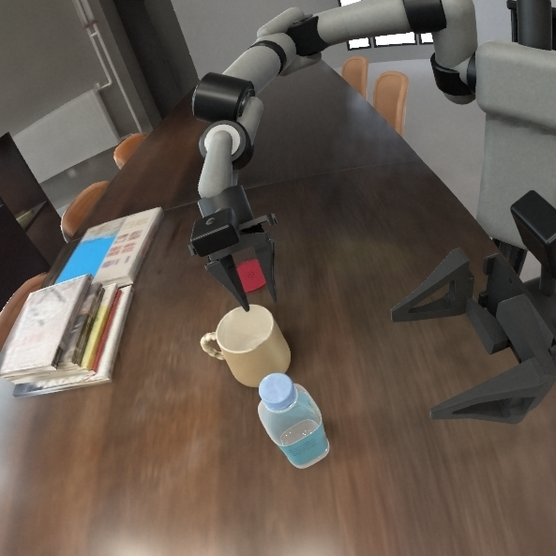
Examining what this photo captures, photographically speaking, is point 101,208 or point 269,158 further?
point 101,208

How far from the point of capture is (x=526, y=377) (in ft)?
0.554

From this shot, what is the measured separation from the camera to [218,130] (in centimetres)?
35.6

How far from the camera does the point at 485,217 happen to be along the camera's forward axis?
24.88 inches

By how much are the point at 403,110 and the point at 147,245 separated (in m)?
1.342

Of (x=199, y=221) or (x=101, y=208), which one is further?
(x=101, y=208)

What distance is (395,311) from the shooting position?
0.888 ft

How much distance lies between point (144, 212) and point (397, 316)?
2.780ft

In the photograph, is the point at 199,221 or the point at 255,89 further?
the point at 255,89

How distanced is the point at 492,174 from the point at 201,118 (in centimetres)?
53.2

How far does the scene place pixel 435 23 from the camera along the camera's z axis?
41.4 centimetres

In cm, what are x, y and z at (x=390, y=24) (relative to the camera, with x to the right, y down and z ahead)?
(18.2, -42.3, 44.8)

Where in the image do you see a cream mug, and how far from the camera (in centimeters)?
[258, 338], 53.6 centimeters

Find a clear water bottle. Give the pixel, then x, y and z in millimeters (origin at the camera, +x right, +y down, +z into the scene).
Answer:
(293, 438), at (15, 149, 299)

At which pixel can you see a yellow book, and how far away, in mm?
(93, 342), 583 mm

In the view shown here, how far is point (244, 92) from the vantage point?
35.6 centimetres

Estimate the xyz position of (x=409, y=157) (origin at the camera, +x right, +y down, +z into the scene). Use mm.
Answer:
(359, -341, 876)

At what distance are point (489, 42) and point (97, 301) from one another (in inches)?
34.21

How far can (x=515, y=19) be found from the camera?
0.405 meters

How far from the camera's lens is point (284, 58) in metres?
0.465
